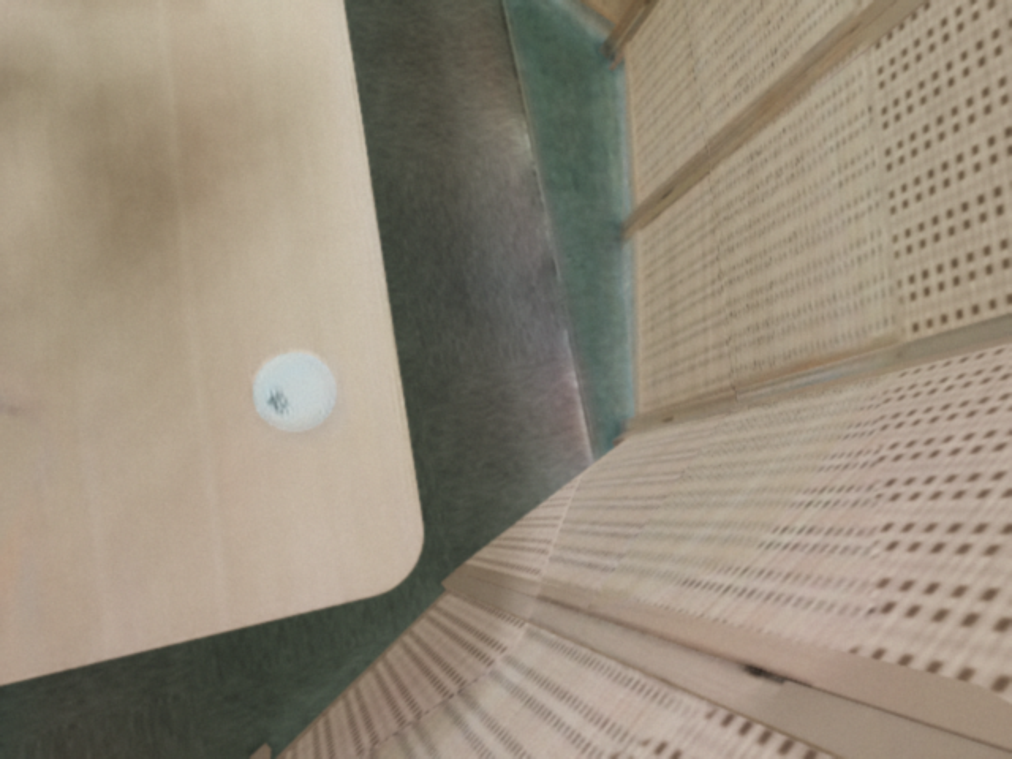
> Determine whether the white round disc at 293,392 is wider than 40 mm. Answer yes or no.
yes
